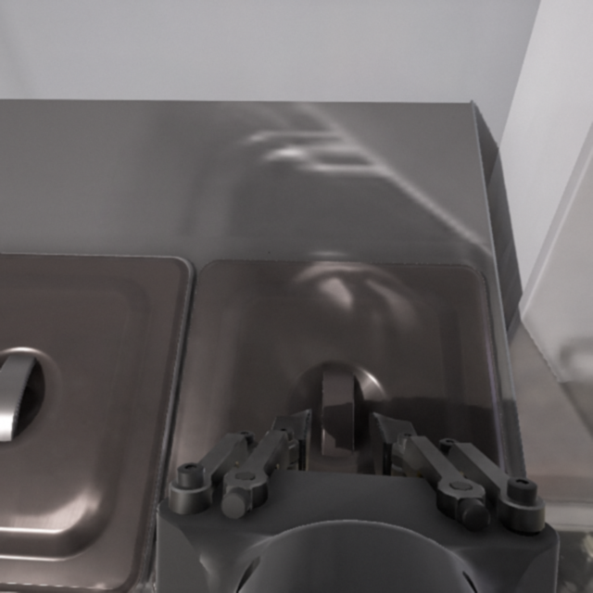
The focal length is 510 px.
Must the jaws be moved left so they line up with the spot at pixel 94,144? Yes
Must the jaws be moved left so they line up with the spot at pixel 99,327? Yes
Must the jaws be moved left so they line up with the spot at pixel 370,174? No
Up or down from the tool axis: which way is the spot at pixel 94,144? Up
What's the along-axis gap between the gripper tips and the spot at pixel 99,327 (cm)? About 2.8 cm
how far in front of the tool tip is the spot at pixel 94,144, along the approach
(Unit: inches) About 4.1 in
